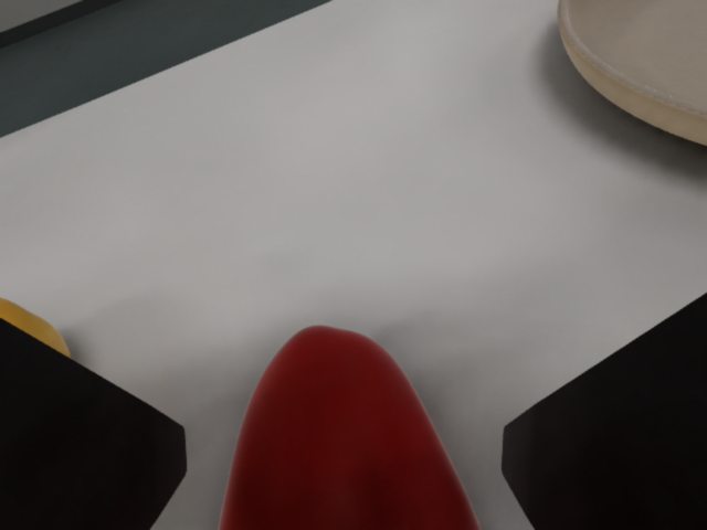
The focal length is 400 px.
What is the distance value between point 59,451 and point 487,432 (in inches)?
4.54

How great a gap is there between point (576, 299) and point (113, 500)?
0.150 meters

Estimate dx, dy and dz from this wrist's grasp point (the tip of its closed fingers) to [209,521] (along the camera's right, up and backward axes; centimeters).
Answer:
(-4.5, -4.1, -3.7)

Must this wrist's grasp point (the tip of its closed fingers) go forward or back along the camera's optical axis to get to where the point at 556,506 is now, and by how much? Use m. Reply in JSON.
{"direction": "back", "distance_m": 0.024}

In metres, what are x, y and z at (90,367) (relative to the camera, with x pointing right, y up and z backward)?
(-0.116, -0.045, -0.175)

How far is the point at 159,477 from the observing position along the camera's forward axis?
0.081 meters

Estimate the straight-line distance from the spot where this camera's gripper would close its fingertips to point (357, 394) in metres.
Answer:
0.012

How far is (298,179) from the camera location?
219mm

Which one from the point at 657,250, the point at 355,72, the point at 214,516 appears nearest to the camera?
the point at 214,516

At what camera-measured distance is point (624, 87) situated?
167 millimetres

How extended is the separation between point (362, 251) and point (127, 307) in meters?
0.116

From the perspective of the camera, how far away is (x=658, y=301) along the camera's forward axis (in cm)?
14.2

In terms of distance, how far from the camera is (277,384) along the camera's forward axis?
102 millimetres

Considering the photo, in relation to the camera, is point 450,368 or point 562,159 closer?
point 450,368

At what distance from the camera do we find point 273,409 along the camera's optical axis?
0.097 meters

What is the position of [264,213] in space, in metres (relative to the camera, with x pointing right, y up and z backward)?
(-0.047, 0.027, -0.209)

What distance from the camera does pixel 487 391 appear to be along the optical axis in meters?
0.136

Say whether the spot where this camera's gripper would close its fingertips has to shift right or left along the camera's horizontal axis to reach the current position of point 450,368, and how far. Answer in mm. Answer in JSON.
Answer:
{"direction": "right", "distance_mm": 37}

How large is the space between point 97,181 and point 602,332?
0.290 metres

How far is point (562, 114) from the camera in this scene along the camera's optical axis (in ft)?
0.679

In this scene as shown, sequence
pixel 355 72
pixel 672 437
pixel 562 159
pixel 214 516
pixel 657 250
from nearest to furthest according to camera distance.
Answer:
pixel 672 437
pixel 214 516
pixel 657 250
pixel 562 159
pixel 355 72

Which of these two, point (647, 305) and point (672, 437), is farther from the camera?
point (647, 305)

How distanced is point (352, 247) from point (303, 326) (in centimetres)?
4.3

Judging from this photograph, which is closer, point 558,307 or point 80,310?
point 558,307

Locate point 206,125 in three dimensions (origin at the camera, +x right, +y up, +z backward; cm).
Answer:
(-10.0, 9.5, -27.1)

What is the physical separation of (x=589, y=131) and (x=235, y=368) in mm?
199

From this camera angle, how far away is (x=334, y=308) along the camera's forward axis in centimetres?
16.7
